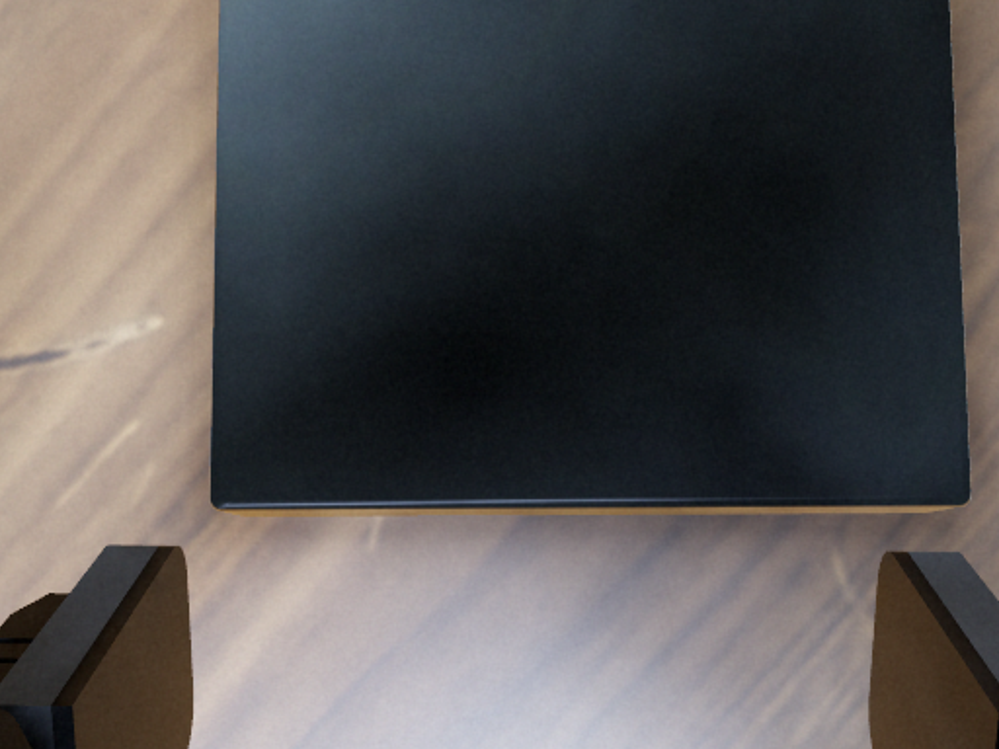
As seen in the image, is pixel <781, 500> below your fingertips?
no
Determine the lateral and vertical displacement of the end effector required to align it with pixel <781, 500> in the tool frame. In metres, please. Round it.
0.04 metres right; 0.01 metres down
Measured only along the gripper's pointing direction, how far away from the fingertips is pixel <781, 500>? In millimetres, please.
76 millimetres
